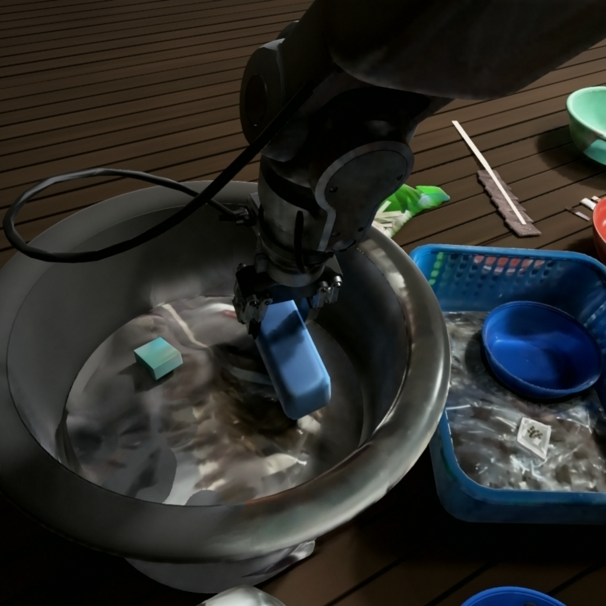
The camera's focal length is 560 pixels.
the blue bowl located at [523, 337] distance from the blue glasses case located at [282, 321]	0.487 m
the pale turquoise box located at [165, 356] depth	0.572 m
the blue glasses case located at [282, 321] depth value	0.564 m
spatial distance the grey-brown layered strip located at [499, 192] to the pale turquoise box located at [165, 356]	0.849 m
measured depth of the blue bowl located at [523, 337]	0.881 m
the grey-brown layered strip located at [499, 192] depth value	1.156 m
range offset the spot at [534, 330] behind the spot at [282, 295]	0.385 m
